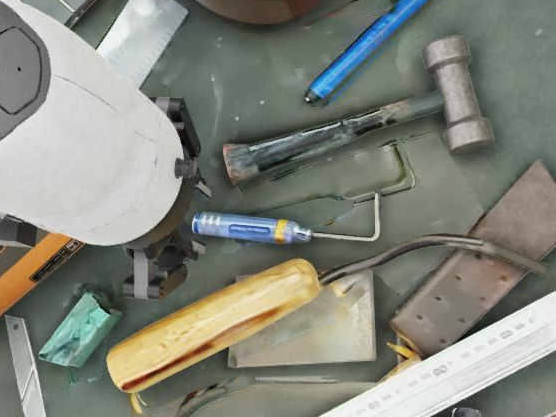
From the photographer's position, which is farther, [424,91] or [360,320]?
[424,91]

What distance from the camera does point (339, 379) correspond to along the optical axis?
2.273 feet

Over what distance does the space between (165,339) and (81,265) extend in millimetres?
119

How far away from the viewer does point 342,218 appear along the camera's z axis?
714 millimetres

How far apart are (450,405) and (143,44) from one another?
0.366m

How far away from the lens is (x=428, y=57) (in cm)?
69.5

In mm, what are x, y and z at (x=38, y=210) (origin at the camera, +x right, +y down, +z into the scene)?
(-109, 1, 431)

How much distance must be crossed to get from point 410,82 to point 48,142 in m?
0.393

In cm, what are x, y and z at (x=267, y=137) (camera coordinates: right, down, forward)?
(-0.8, -5.4, 73.7)

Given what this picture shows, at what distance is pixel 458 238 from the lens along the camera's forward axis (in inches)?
26.03

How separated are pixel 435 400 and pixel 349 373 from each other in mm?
70

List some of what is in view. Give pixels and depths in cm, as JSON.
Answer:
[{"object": "long metal ruler", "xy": [399, 393], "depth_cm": 65.5}, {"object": "teal block", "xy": [69, 336], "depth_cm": 70.6}]

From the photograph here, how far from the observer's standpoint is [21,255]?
71.4 centimetres

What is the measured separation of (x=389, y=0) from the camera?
73.8 cm

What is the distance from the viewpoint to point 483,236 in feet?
2.209

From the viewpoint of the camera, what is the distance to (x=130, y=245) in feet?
1.884
